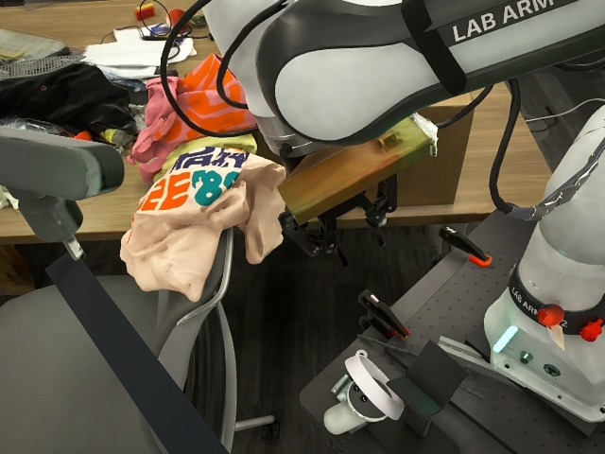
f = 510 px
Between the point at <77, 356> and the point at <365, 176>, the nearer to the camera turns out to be the point at <365, 176>.
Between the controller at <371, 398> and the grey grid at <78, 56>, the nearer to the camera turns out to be the controller.
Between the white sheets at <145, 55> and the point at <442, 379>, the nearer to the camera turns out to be the point at <442, 379>.
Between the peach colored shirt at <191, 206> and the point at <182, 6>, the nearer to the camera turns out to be the peach colored shirt at <191, 206>.
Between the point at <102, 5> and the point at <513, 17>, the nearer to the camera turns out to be the point at <513, 17>.
